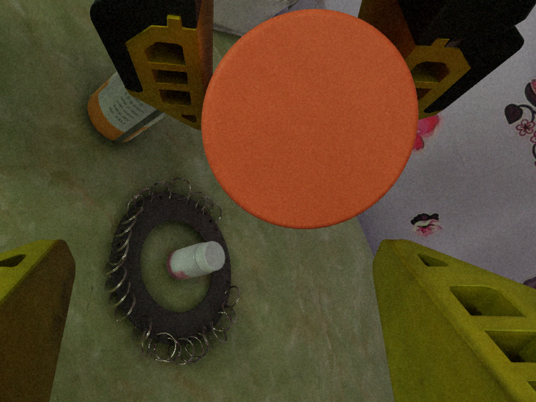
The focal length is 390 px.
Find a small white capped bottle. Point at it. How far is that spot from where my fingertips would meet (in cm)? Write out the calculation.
Where the fingertips would meet: pixel (223, 251), depth ≈ 10.4 cm
Small white capped bottle: pixel (185, 257), depth ≈ 33.9 cm
Ahead = object depth − fingertip depth = 33.9 − 10.4 = 23.5 cm
Right of the fingertips ≈ -4.0 cm
Down from the fingertips ≈ 3.5 cm
Straight-line distance = √(ahead² + right² + down²) = √(23.5² + (-4.0)² + 3.5²) = 24.1 cm
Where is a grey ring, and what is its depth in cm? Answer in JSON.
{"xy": [151, 218], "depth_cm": 35.3}
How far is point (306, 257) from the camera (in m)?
0.528
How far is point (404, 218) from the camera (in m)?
0.652
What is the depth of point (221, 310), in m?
0.387
